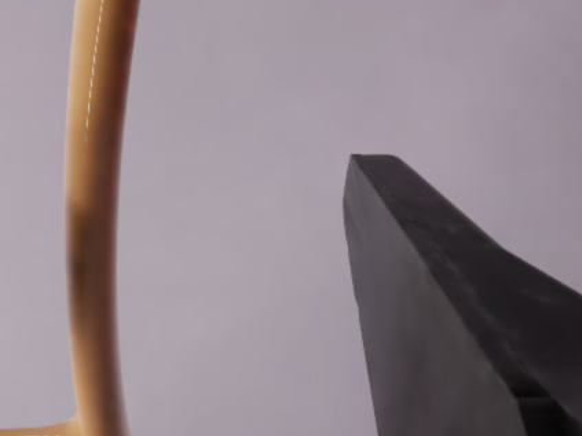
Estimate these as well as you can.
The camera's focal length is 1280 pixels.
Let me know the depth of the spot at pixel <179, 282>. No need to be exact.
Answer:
Approximately 53 centimeters
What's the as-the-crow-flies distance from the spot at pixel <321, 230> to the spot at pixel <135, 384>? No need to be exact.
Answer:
Approximately 10 centimeters
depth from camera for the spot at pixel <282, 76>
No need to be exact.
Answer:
Approximately 52 centimeters
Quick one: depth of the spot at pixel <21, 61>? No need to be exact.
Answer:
Approximately 53 centimeters
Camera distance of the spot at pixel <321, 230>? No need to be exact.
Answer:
Approximately 53 centimeters
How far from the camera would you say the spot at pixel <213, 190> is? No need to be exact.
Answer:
Approximately 53 centimeters
